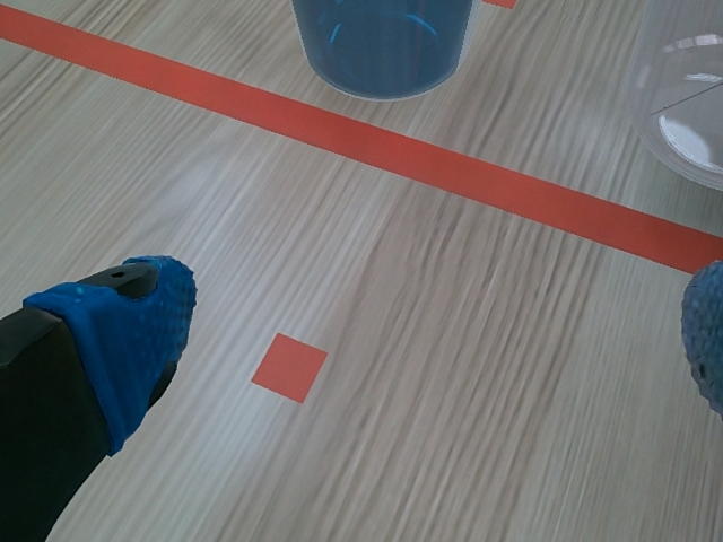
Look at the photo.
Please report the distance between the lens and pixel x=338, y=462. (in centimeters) Maybe 19.4 cm.
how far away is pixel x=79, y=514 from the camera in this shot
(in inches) I'd estimate 7.4 in.
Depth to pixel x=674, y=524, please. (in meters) 0.182 m.
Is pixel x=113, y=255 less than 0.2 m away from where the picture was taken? nope
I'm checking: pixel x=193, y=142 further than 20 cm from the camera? yep
